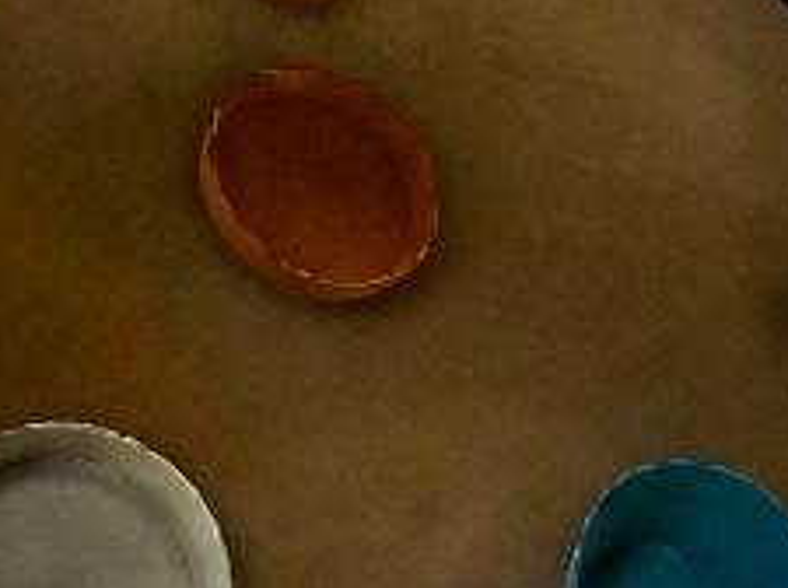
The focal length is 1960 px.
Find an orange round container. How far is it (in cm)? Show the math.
Pixel: (351, 194)
Edge pixels: (227, 93), (407, 272)
Size in pixels = √((407 − 227)² + (272 − 93)²) = 254 px
Real size ≈ 8.8 cm
Distance from the camera = focal length × real size ÷ size in pixels = 1960 × 8.8 ÷ 254 = 67.9 cm
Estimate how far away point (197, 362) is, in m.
0.628
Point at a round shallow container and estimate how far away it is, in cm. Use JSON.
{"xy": [75, 586], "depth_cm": 56.3}
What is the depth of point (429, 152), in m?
0.731
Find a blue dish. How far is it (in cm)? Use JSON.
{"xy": [719, 582], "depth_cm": 69.3}
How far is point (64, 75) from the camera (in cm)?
66.0
